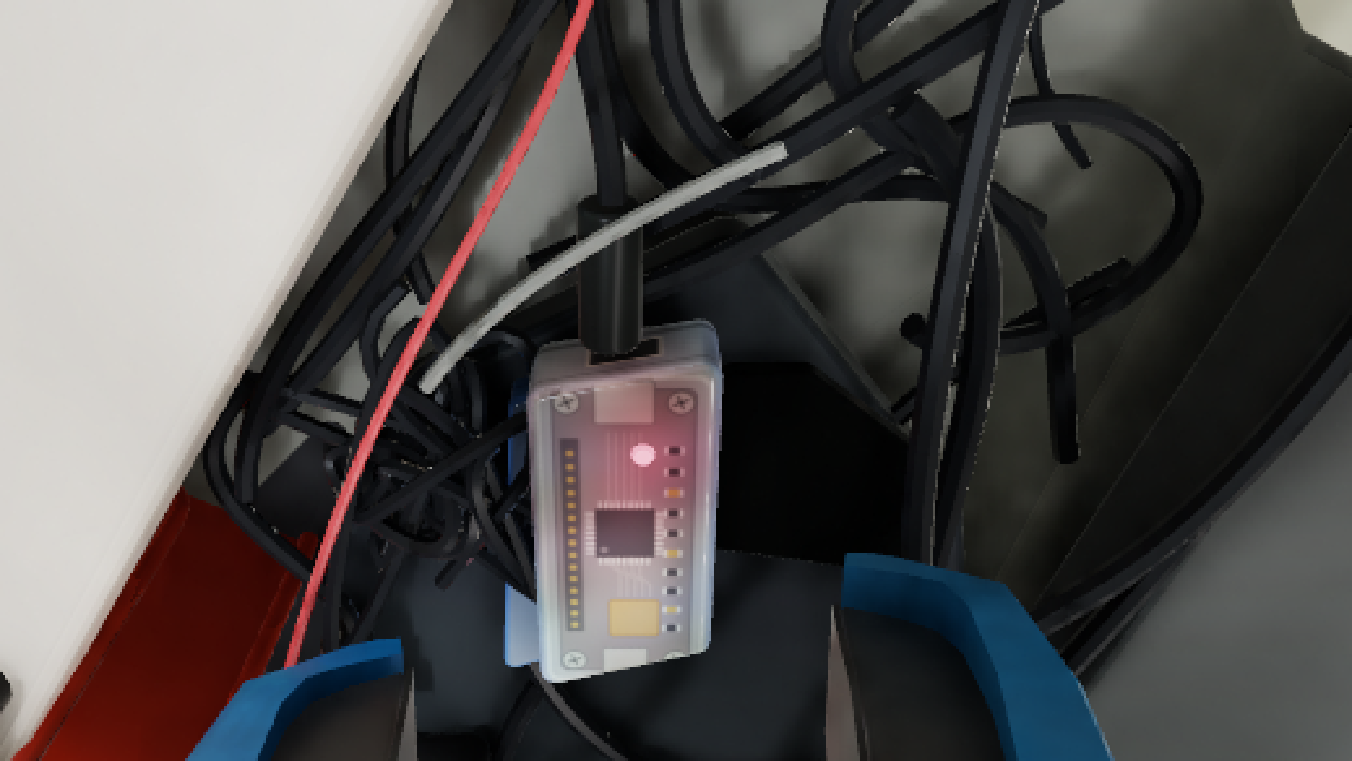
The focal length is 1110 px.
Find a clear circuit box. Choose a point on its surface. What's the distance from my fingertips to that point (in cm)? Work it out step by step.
Where the fingertips would meet: at (620, 710), depth ≈ 14.1 cm
Clear circuit box: at (623, 483), depth ≈ 18.0 cm
Forward = object depth − fingertip depth = 18.0 − 14.1 = 3.9 cm
Right of the fingertips ≈ 0.0 cm
Down from the fingertips ≈ -2.3 cm
Distance = √(forward² + right² + down²) = √(3.9² + 0.0² + (-2.3)²) = 4.5 cm
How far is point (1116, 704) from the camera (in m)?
0.201
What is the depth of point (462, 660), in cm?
23.2
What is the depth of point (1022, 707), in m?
0.109
